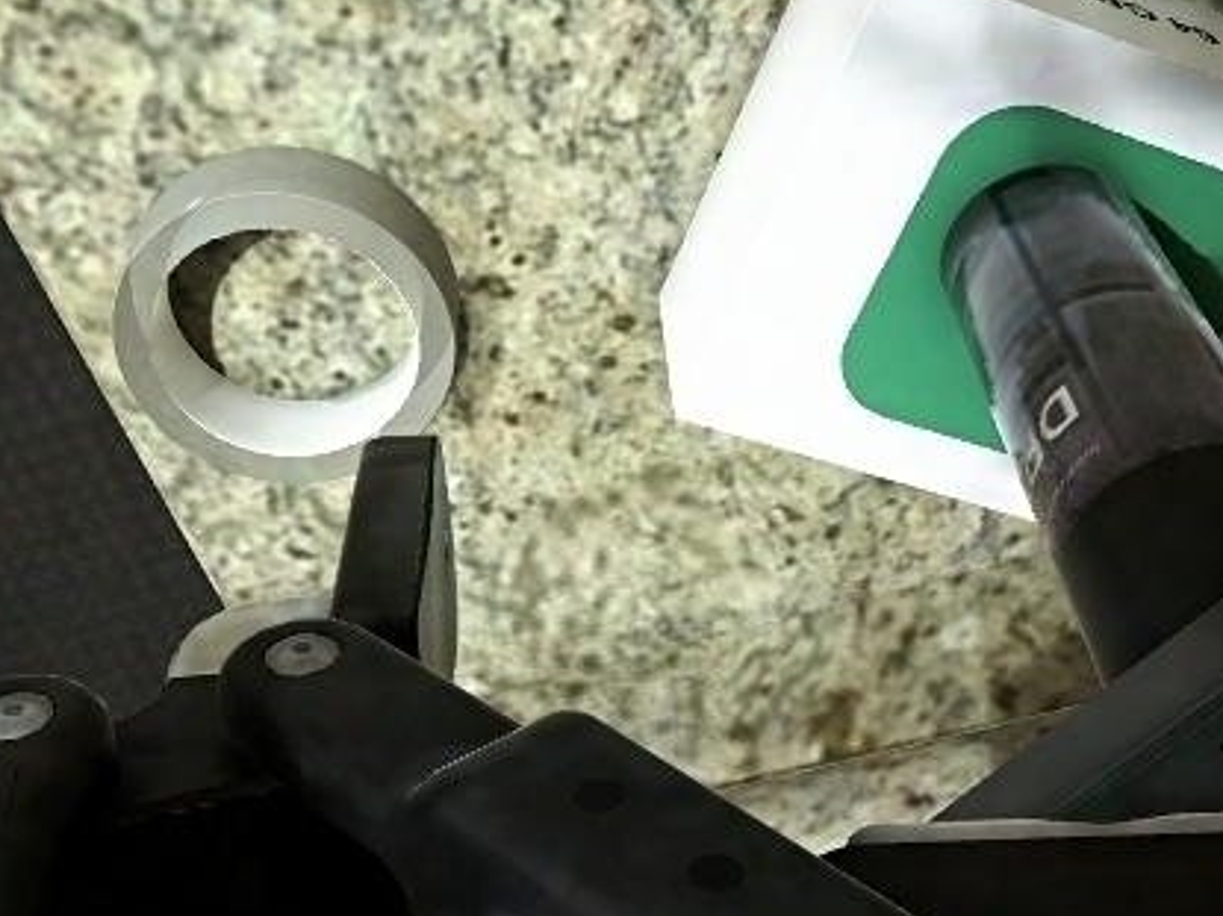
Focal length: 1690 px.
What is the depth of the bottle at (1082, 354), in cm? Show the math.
Actual span ≈ 4.9 cm
Edges: (985, 397), (1196, 305)
Span in the image = sqrt((1196 - 985)^2 + (397 - 305)^2) = 230 px
Distance from the camera = focal length * actual span / span in the image = 1690 * 4.9 / 230 = 36.0 cm
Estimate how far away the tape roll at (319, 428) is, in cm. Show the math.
Actual span ≈ 9.9 cm
Edges: (111, 315), (458, 315)
Span in the image = 458 - 111 = 347 px
Distance from the camera = focal length * actual span / span in the image = 1690 * 9.9 / 347 = 48.2 cm
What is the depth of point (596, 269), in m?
0.513
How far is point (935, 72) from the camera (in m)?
0.407
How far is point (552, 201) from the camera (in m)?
0.499
